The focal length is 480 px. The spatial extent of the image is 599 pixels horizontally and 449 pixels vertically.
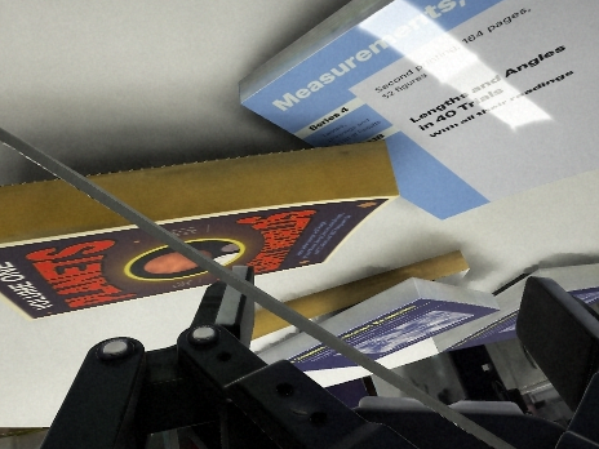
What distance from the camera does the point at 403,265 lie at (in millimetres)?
473

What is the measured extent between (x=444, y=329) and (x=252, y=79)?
481mm

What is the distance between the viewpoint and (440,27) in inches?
7.05

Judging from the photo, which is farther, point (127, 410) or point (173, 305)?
point (173, 305)

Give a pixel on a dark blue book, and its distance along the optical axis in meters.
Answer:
[412,321], 0.491 meters

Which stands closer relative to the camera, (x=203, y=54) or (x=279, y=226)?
(x=203, y=54)

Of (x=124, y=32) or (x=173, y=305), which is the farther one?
(x=173, y=305)

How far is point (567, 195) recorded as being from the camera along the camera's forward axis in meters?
0.444

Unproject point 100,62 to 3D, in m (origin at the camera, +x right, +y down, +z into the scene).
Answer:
(-0.076, -0.062, 0.182)

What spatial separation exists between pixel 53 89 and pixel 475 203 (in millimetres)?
269

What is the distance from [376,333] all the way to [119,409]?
42.3 cm

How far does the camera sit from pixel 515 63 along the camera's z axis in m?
0.204

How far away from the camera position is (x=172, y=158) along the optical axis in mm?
240

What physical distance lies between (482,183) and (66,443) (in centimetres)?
28.5

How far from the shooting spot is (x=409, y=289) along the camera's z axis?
1.341 feet

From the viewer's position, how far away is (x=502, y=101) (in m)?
0.229

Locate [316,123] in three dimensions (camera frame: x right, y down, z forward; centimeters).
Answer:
(0.8, -4.7, 22.6)

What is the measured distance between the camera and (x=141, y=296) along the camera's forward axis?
1.009 ft
